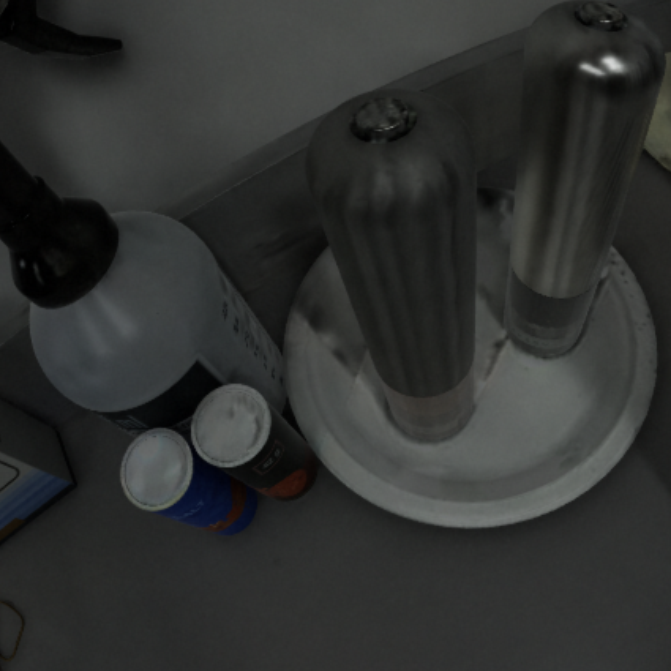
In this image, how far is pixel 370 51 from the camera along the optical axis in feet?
1.005

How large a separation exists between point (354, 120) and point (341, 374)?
223 mm

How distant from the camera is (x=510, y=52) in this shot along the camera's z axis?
0.327 m

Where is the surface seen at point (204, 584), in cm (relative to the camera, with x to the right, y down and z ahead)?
(-8.2, 14.7, 32.0)

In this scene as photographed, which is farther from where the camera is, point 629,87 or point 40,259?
point 40,259

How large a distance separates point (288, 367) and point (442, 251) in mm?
196

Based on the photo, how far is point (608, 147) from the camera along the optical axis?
0.586 ft

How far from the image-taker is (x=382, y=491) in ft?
0.996

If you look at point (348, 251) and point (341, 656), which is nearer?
point (348, 251)

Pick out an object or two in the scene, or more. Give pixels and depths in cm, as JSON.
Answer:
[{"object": "grinder", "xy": [442, 408], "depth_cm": 28.2}, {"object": "spray bottle", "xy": [98, 311], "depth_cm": 22.5}, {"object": "blue salt shaker", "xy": [188, 491], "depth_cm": 25.5}]

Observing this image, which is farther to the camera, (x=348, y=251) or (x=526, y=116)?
(x=526, y=116)

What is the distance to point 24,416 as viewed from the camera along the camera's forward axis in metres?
0.351

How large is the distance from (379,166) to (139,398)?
157 millimetres

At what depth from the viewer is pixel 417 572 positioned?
29.8cm

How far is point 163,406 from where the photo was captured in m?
0.258

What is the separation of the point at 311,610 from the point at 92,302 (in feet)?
0.667

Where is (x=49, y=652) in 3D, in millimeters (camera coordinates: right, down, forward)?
(-201, 207, 319)

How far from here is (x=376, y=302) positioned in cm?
19.2
